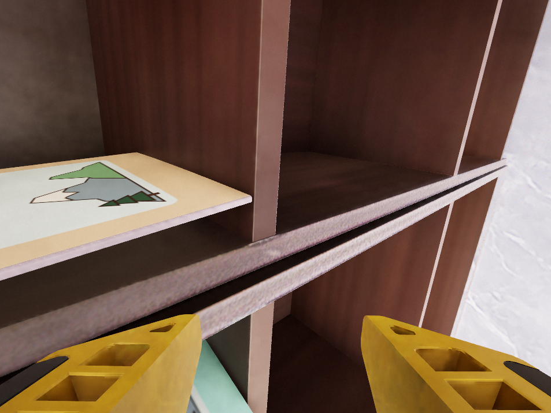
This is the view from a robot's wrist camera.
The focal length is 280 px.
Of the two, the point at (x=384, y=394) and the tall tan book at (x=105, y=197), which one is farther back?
The tall tan book at (x=105, y=197).
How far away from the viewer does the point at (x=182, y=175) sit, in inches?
About 7.2 inches.
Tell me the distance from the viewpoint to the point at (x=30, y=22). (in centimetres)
About 26.5 centimetres.
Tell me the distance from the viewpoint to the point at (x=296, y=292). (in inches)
About 27.3 inches.
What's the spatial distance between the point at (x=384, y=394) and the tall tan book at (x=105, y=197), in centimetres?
About 14.6 centimetres.
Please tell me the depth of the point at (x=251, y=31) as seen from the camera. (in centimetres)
About 13.0 centimetres.
